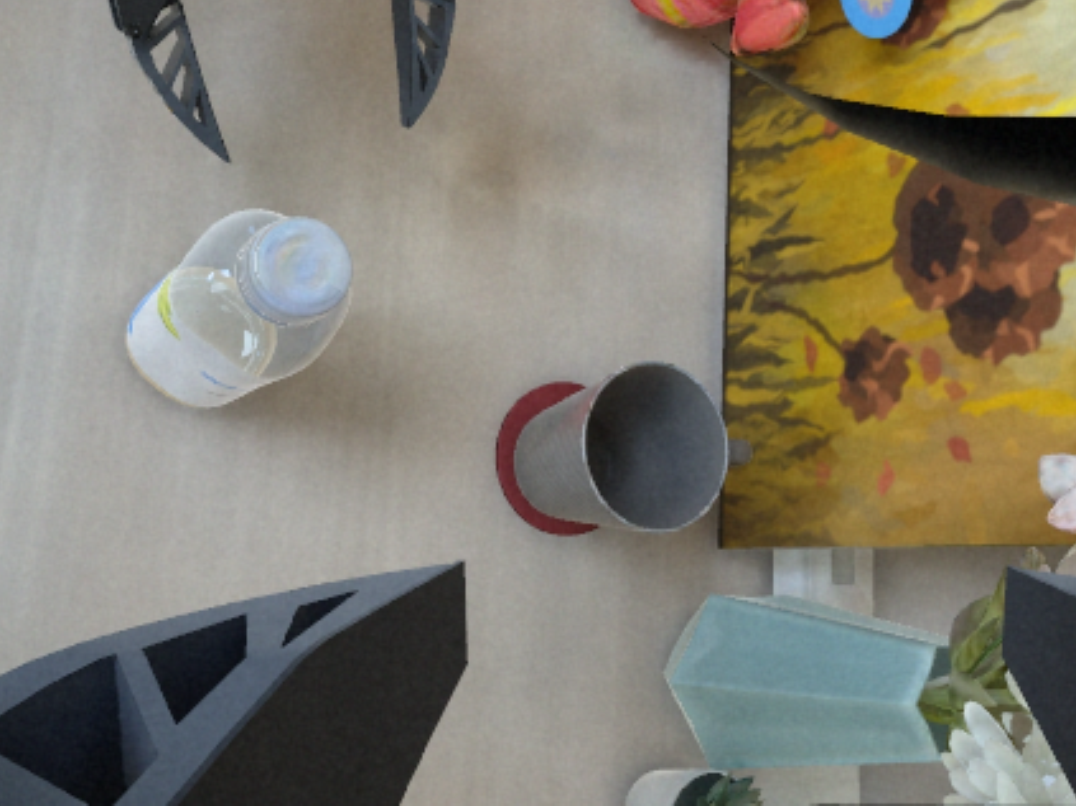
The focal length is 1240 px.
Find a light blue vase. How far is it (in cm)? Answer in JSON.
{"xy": [731, 654], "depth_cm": 66.7}
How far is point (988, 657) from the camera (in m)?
0.565
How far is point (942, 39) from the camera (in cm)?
70.2
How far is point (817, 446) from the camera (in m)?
0.719
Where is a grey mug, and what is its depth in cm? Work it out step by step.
Pixel: (627, 420)
Edge pixels: (538, 511), (719, 411)
Apparent size = √((719 - 538)² + (511 - 411)²) = 207 px
Real size ≈ 11.7 cm
Depth = focal length · real size / apparent size = 1240 · 11.7 / 207 = 70.1 cm
